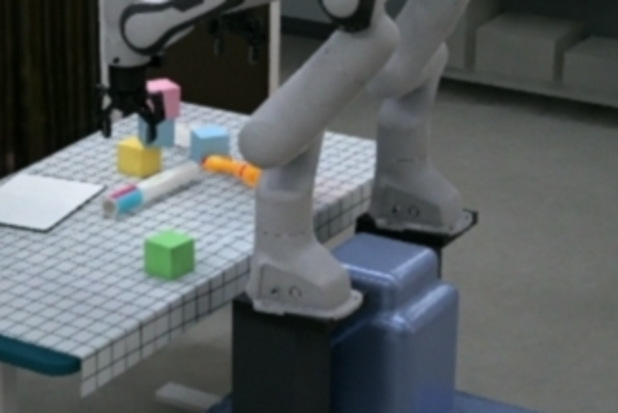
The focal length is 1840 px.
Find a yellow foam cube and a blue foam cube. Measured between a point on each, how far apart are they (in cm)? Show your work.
Yellow foam cube: at (127, 162), depth: about 420.3 cm
Blue foam cube: at (200, 137), depth: about 424.8 cm
Difference in the image plane: about 17.5 cm
Depth difference = 424.8 - 420.3 = 4.5 cm
Straight-line distance = sqrt(difference in the image plane^2 + depth difference^2) = sqrt(17.5^2 + 4.5^2) = 18.1 cm
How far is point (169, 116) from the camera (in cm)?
416.4
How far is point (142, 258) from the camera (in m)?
3.741
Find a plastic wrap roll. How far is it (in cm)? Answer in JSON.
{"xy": [133, 194], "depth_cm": 398.4}
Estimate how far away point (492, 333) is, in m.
5.133
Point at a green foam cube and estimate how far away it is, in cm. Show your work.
Position in the image: (173, 246)
Opposite edges: (143, 255), (193, 255)
Apparent size = 193 - 143 = 50 px
Real size: about 9.8 cm
Depth = focal length * real size / apparent size = 1840 * 9.8 / 50 = 360.6 cm
